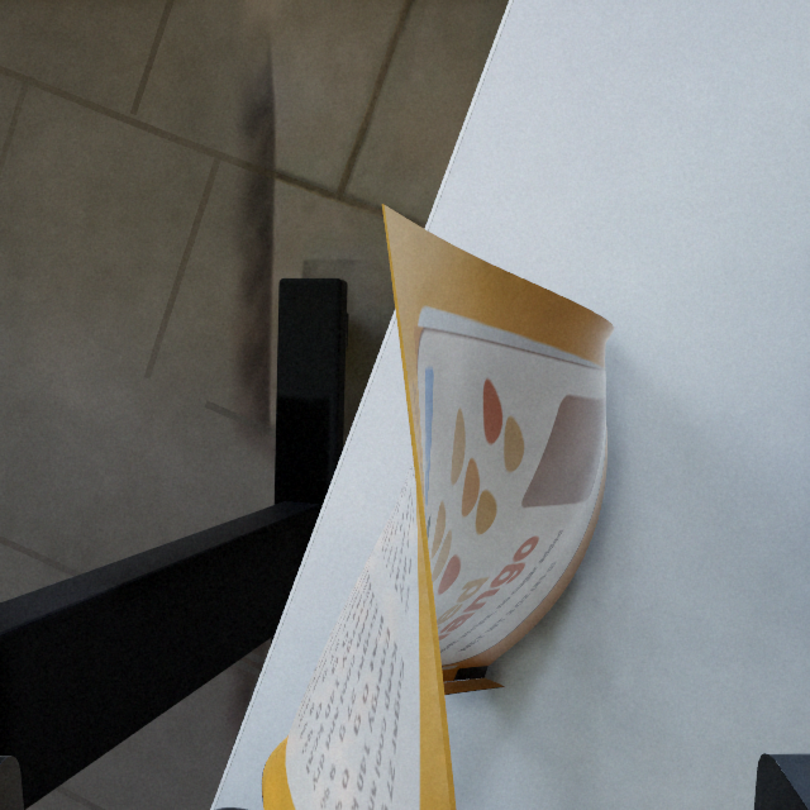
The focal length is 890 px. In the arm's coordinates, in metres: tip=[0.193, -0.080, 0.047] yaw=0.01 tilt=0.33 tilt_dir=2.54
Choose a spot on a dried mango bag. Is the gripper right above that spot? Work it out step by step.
Dried mango bag: at (499, 525)
Where the gripper would land: (432, 699)
Error right in the image ≈ -0.007 m (measured parallel to the ground, though from here the point appears right of the landing spot)
Error up in the image ≈ 0.009 m
Image right, in the arm's axes = (cos(yaw), sin(yaw)) = (cos(0.01), sin(0.01)) = (1.000, 0.010)
Image up, in the arm's axes = (-sin(yaw), cos(yaw)) = (-0.010, 1.000)
Move = error right · image right + error up · image up = -0.007 · (1.000, 0.010) + 0.009 · (-0.010, 1.000) = (-0.007, 0.009) m
Goal = tip + move = (0.193, -0.080) + (-0.007, 0.009) = (0.186, -0.071) m
Distance to move = √((-0.007)² + 0.009²) = 0.011 m
Lined up (within 0.02 m)? 0.011 < 0.02, so yes
